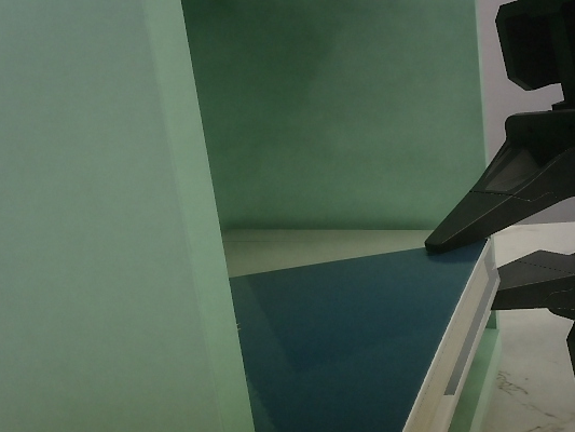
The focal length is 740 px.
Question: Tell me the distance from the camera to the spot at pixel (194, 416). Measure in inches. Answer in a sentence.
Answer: The depth is 6 inches.

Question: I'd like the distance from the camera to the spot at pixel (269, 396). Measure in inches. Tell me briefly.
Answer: 8 inches from the camera.

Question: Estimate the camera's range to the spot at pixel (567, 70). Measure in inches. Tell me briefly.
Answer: Roughly 12 inches from the viewpoint.

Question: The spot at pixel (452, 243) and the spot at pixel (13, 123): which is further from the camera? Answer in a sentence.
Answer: The spot at pixel (452, 243), it's more distant.

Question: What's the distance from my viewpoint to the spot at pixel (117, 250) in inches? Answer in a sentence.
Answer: The camera is 5 inches from the spot at pixel (117, 250).

